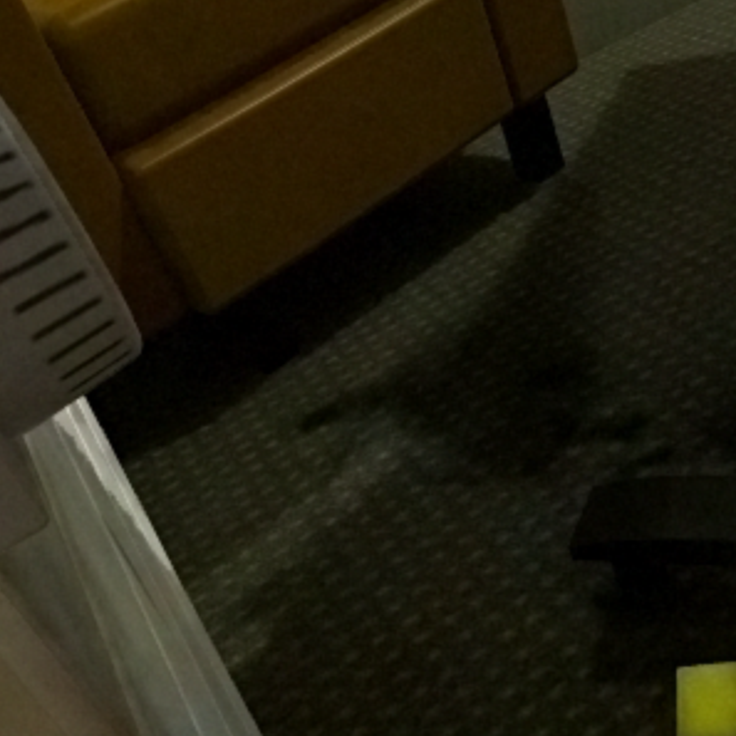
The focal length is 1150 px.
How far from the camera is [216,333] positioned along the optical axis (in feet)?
4.948

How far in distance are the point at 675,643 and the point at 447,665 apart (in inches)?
7.07

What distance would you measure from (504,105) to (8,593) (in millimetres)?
1270

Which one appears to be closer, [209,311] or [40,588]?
[40,588]

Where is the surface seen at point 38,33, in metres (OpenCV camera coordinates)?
(-0.303, -0.309, 1.142)

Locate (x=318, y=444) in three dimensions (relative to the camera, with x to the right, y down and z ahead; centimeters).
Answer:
(-5.0, 8.1, 120.9)

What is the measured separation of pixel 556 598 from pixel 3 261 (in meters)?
0.751

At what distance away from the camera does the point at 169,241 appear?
1221 mm

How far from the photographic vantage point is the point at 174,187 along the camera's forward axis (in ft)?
3.955

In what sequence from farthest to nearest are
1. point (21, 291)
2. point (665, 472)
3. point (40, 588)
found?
point (665, 472) → point (40, 588) → point (21, 291)

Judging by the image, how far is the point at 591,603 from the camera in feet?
2.890

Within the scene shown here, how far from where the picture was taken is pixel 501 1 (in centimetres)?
137.2

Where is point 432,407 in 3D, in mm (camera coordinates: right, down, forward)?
(67, 42, 1189)

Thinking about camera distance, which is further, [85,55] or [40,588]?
[85,55]

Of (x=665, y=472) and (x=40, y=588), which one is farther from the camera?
(x=665, y=472)

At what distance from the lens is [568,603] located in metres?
0.890

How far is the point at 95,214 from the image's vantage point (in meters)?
1.207

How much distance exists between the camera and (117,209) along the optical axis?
1.218 m

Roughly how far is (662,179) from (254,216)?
0.517 m

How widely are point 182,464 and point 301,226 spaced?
0.952 feet

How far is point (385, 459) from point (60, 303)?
93.9cm

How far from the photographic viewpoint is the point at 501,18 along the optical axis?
4.521 ft

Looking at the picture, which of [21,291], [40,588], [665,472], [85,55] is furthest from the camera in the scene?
[85,55]
